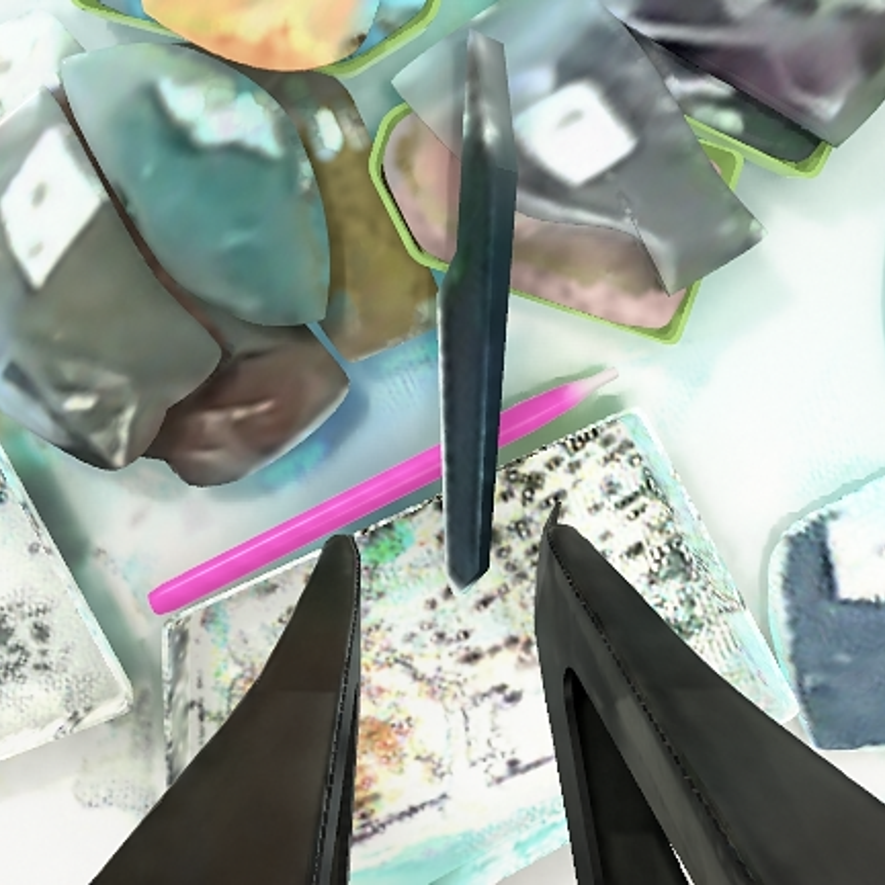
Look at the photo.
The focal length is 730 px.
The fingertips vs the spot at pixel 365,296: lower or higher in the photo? lower
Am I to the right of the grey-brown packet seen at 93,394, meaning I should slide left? yes
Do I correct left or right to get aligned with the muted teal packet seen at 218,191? left
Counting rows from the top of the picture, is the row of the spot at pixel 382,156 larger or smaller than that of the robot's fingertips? smaller
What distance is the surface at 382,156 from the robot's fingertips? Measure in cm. 10.0 centimetres
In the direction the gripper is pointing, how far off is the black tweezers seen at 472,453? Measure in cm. 4.7 centimetres
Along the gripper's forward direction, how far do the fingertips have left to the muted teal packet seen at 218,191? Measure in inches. 3.5 inches
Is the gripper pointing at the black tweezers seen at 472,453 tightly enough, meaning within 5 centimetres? yes
